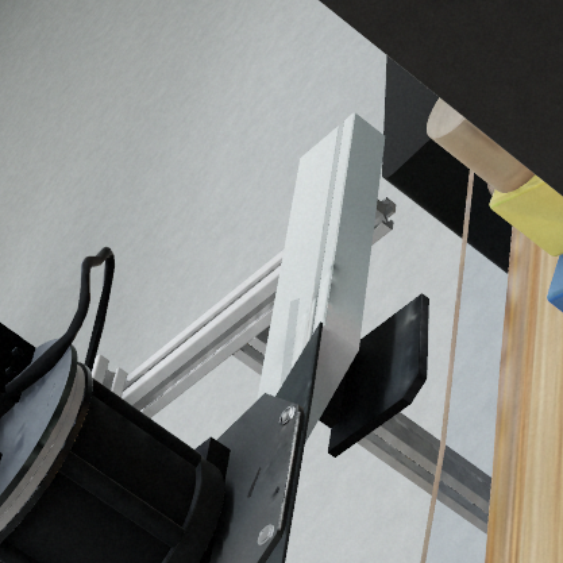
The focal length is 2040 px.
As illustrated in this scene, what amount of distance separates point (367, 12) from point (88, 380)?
412 millimetres

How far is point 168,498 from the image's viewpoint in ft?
2.619

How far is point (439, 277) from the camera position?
2163 mm

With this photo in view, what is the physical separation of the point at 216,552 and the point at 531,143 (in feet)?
1.351

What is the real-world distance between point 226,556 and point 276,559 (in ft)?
0.114

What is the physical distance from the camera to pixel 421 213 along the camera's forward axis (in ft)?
7.531

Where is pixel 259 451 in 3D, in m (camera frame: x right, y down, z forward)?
(-0.009, 0.069, 0.827)

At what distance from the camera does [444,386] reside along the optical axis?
6.589 ft

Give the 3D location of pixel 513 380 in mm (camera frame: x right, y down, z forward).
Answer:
(85, 36, 748)

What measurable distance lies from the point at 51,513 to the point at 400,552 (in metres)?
1.139

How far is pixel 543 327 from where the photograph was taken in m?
0.754

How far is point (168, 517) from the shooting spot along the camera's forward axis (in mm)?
796

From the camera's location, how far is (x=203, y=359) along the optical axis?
1077mm

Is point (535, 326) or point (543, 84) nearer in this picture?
point (543, 84)

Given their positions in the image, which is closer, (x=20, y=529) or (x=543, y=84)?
(x=543, y=84)

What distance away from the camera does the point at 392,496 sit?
1963 mm

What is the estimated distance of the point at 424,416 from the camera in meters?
2.006

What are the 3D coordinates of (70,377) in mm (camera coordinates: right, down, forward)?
(-81, 37, 782)

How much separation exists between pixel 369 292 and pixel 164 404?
120.1 centimetres

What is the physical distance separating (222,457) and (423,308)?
0.117 m
